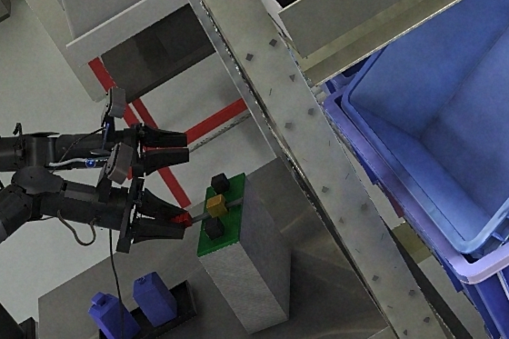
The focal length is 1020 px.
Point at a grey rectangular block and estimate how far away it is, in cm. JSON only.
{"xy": [246, 291], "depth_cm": 146.3}
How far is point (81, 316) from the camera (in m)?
1.78
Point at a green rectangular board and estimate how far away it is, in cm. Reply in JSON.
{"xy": [211, 232], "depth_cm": 143.5}
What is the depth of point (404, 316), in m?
1.35
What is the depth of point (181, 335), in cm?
158.6
